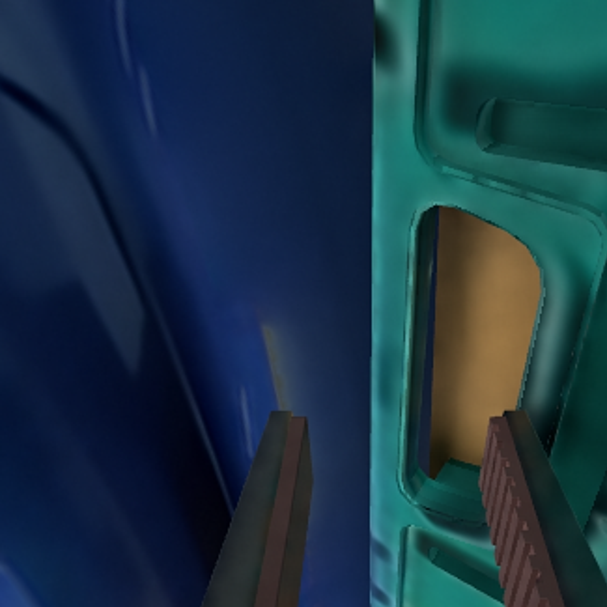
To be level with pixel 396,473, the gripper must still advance 21 mm.
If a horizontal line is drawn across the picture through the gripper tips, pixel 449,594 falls below it.
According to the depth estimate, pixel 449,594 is 159 mm from the camera.
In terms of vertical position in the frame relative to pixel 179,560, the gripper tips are further up.
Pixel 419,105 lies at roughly 87 mm from the camera.
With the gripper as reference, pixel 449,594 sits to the right.
